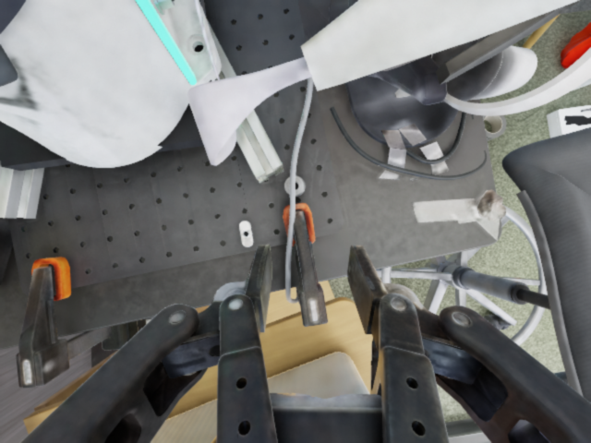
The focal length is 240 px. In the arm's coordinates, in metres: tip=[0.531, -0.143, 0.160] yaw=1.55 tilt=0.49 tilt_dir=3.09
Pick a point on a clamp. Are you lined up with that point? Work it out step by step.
Clamp: pixel (317, 316)
Going straight down, the gripper lands at: (303, 247)
Offset right in the picture ≈ 0.010 m
Offset up in the picture ≈ -0.054 m
Picture right, in the arm's axes = (cos(yaw), sin(yaw)) = (cos(1.55), sin(1.55)) = (0.021, 1.000)
Picture up, in the arm's axes = (-sin(yaw), cos(yaw)) = (-1.000, 0.021)
Move = offset right * picture right + offset up * picture up = 0.010 * (0.021, 1.000) + (-0.054) * (-1.000, 0.021) = (0.054, 0.009) m
Target = tip + move = (0.531, -0.143) + (0.054, 0.009) = (0.585, -0.134) m
Distance to move = sqrt(0.054^2 + 0.009^2) = 0.055 m
Lined up (within 0.02 m)? 0.055 >= 0.02, so no
